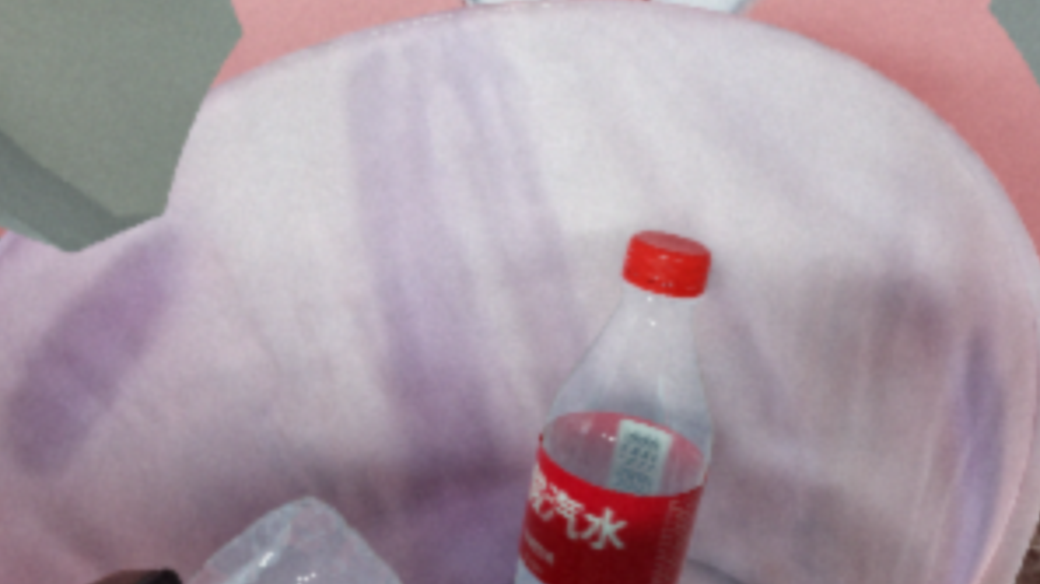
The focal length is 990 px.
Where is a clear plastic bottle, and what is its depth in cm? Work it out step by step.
Location: (646, 403)
Edge pixels: (521, 526), (682, 566)
Apparent span = sqrt((682 - 521)^2 + (566 - 526)^2) = 166 px
True span ≈ 6.0 cm
Distance = focal length * true span / apparent span = 990 * 6.0 / 166 = 35.8 cm
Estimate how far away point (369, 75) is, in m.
0.320
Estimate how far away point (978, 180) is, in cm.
22.8
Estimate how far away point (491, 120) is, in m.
0.337
